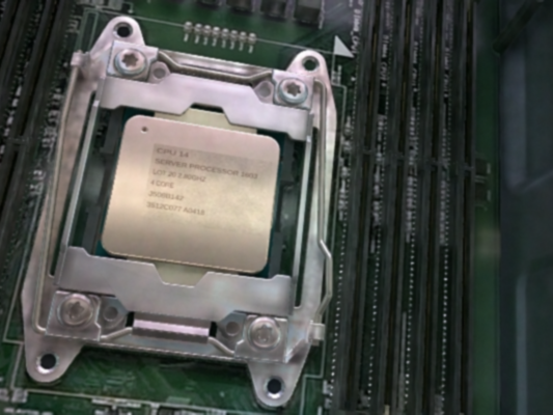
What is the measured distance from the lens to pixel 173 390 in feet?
0.472

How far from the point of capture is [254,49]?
0.174m

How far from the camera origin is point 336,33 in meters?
0.180

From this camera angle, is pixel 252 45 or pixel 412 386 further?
pixel 252 45

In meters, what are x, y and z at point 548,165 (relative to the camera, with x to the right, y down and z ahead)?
(0.077, -0.012, 0.160)

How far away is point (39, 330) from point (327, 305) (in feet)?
0.235

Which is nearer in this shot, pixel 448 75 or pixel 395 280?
pixel 395 280

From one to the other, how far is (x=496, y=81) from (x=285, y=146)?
3.00 inches

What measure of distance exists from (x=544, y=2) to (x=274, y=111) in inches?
3.67

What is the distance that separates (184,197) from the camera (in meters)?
0.149

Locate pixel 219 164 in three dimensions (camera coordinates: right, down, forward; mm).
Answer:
(-15, -12, 153)

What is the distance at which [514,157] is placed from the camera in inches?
6.90

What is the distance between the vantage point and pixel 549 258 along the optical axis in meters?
0.146

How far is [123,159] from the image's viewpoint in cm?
15.0

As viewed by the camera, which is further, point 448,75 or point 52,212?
point 448,75

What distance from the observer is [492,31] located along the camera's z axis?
0.620ft

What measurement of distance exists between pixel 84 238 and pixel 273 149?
0.180 feet
